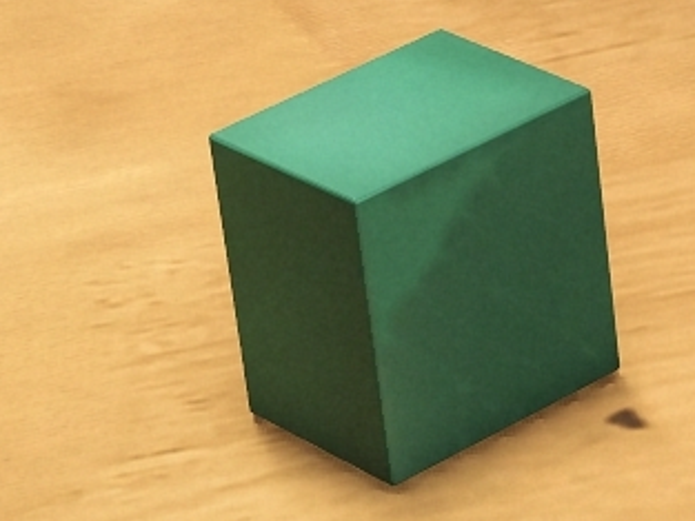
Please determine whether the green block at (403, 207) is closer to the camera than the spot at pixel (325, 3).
yep
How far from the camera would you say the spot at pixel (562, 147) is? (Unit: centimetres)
47.8 cm
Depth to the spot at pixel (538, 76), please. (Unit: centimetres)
48.2 cm
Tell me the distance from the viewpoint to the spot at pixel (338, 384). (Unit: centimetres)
47.8 cm
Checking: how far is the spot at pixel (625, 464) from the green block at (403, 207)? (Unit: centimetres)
3.8 cm
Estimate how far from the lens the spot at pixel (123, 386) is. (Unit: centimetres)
50.5 cm
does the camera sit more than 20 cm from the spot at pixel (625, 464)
yep
